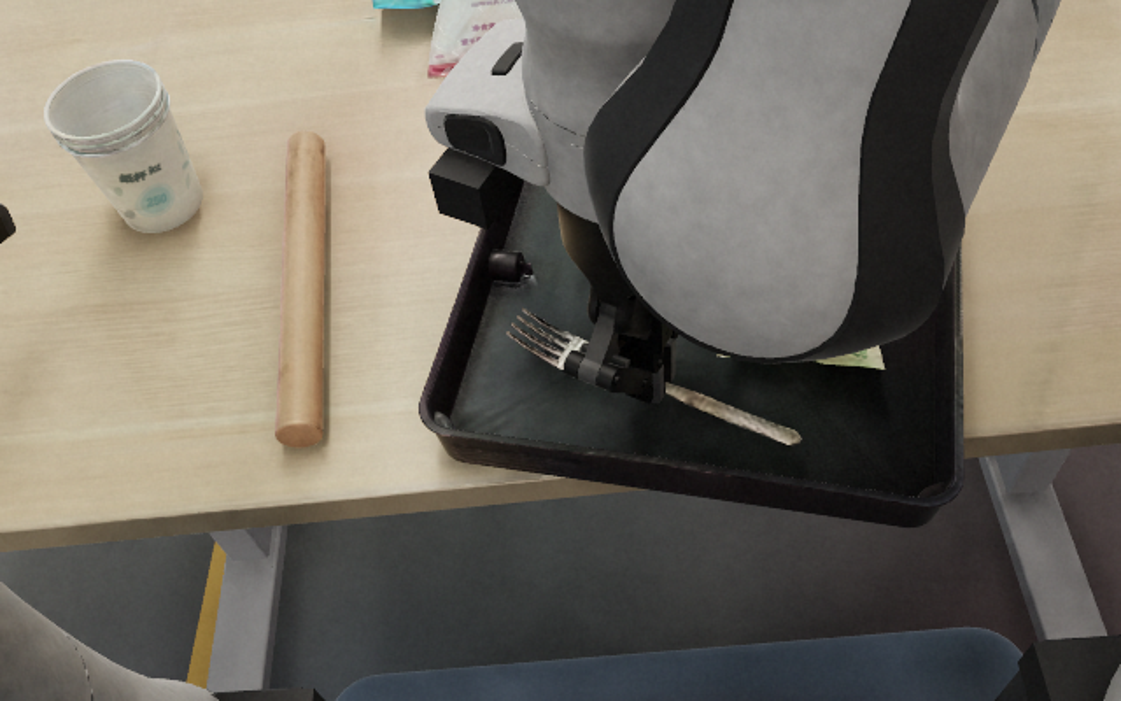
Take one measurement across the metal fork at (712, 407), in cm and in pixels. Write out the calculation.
Physical size ~ 7.6 cm
Opposite edges: (665, 389), (800, 441)
Size in the image = sqrt((800 - 665)**2 + (441 - 389)**2) = 145 px
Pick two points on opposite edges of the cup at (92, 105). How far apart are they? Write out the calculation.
Physical size ~ 7.3 cm
Opposite edges: (45, 122), (160, 83)
Size in the image = sqrt((160 - 45)**2 + (122 - 83)**2) = 121 px
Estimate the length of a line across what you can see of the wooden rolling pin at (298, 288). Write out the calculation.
Physical size ~ 2.6 cm
Opposite edges: (280, 288), (324, 289)
Size in the image = sqrt((324 - 280)**2 + (289 - 288)**2) = 44 px
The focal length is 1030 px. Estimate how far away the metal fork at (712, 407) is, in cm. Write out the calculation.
Distance from the camera = focal length * physical size / size in the image = 1030 * 7.6 / 145 = 54.0 cm
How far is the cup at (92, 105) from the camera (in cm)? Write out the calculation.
Distance from the camera = focal length * physical size / size in the image = 1030 * 7.3 / 121 = 62.1 cm
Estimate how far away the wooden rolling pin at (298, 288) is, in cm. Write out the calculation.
Distance from the camera = focal length * physical size / size in the image = 1030 * 2.6 / 44 = 60.9 cm
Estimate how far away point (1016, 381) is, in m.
0.572
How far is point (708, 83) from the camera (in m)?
0.227
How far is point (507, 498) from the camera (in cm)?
58.0
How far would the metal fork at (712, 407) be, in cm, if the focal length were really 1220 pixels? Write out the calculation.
Distance from the camera = focal length * physical size / size in the image = 1220 * 7.6 / 145 = 63.9 cm
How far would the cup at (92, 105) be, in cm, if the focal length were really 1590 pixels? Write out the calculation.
Distance from the camera = focal length * physical size / size in the image = 1590 * 7.3 / 121 = 95.9 cm
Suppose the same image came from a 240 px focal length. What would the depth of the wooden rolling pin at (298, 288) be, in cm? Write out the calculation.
Distance from the camera = focal length * physical size / size in the image = 240 * 2.6 / 44 = 14.2 cm
